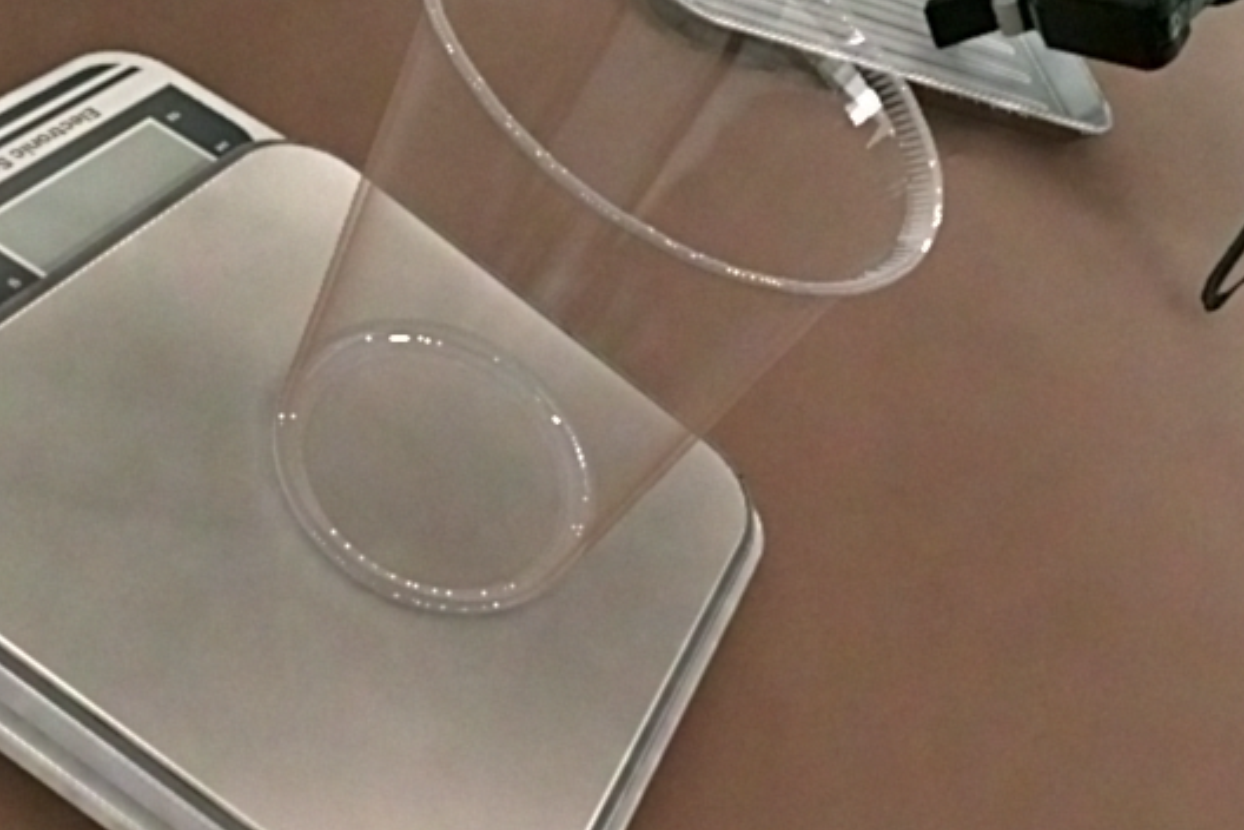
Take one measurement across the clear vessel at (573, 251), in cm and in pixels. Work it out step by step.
Real size ≈ 6.2 cm
Edge pixels: (358, 187), (813, 323)
Apparent size = sqrt((813 - 358)^2 + (323 - 187)^2) = 475 px
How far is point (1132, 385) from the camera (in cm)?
41.1
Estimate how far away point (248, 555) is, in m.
0.182
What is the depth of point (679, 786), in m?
0.242
